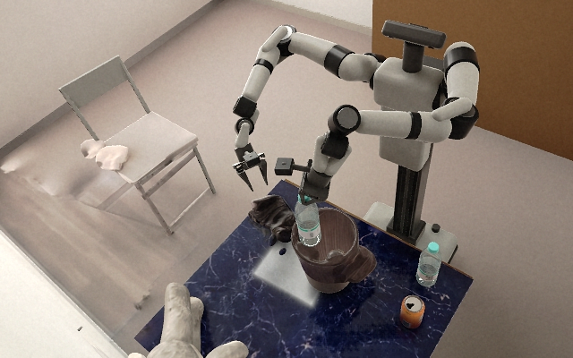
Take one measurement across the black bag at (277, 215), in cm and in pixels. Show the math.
True size ≈ 12.5 cm
Edges: (263, 226), (289, 207)
Apparent size = √((289 − 263)² + (226 − 207)²) = 32 px
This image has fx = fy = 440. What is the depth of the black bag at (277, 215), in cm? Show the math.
Distance = focal length × true size / apparent size = 440 × 12.5 / 32 = 171.9 cm
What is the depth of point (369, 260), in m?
1.383
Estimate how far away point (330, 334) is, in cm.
139.0
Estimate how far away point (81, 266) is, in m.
2.613
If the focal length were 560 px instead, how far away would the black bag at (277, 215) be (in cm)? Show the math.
Distance = focal length × true size / apparent size = 560 × 12.5 / 32 = 218.8 cm
